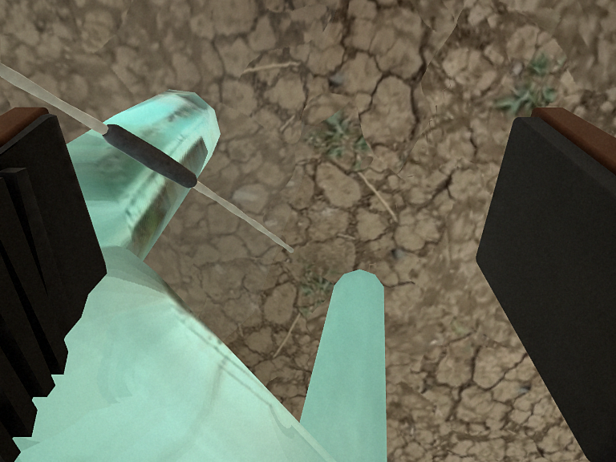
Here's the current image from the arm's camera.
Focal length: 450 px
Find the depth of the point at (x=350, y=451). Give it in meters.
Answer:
0.274
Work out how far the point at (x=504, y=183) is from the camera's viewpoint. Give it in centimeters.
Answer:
6.5
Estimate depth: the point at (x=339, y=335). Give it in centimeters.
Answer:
39.6
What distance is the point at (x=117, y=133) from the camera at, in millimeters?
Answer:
139
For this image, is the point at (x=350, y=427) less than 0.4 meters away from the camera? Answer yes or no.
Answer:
yes
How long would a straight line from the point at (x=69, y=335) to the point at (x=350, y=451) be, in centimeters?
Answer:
18.6
